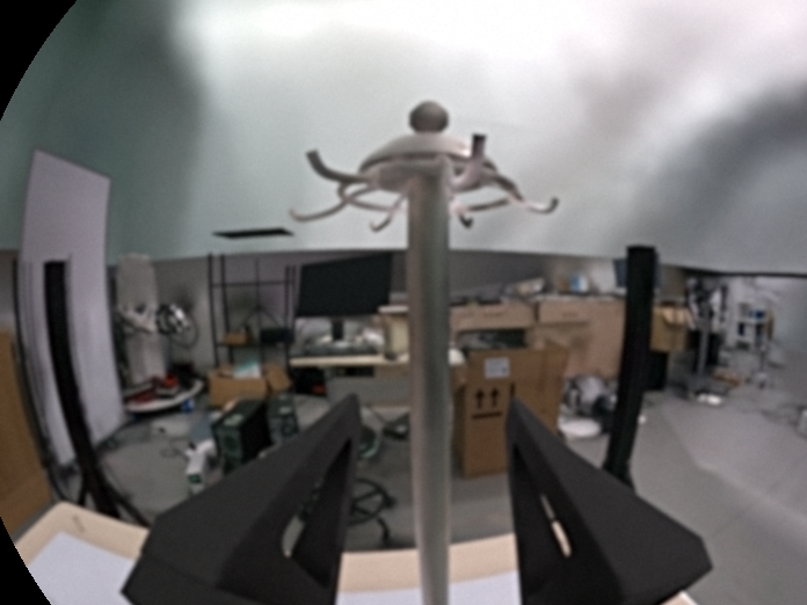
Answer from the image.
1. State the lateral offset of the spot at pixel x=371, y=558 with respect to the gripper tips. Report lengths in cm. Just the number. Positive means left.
9.9
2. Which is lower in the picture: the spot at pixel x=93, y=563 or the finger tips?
The spot at pixel x=93, y=563.
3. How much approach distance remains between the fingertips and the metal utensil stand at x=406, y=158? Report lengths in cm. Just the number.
4.0
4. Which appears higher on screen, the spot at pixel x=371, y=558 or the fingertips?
The fingertips.
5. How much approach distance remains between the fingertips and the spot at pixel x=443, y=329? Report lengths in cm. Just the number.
3.5
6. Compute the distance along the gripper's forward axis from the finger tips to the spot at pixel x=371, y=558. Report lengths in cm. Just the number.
8.1
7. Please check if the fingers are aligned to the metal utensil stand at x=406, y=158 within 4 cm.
Nope.
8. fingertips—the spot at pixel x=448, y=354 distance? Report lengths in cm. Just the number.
3.4
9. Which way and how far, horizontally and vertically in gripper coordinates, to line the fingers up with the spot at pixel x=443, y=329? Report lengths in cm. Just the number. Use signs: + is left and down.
-0.3, -1.0
